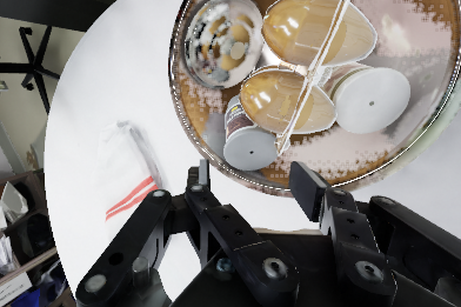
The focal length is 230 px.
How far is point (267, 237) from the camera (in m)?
0.09
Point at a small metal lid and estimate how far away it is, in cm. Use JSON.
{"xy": [228, 26], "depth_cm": 20.4}
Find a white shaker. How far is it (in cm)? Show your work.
Location: (388, 93)
Endpoints: (357, 134), (369, 67)
Apparent size = sqrt((369 - 357)^2 + (134 - 67)^2) = 68 px
Real size ≈ 4.5 cm
Depth = focal length * real size / apparent size = 230 * 4.5 / 68 = 15.2 cm
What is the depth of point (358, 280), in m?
0.06
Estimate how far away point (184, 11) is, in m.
0.20
